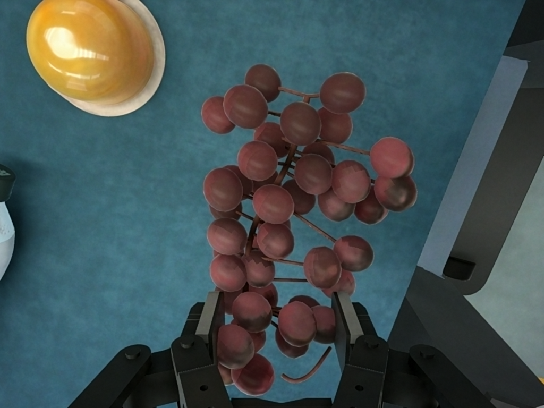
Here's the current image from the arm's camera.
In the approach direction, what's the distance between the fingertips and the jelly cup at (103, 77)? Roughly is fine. Something like 10 cm.
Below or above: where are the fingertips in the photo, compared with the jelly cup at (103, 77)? In the photo, the fingertips are below the jelly cup at (103, 77).
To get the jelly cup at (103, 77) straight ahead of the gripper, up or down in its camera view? Up from the camera's view.
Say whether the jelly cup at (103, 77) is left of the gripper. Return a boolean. true
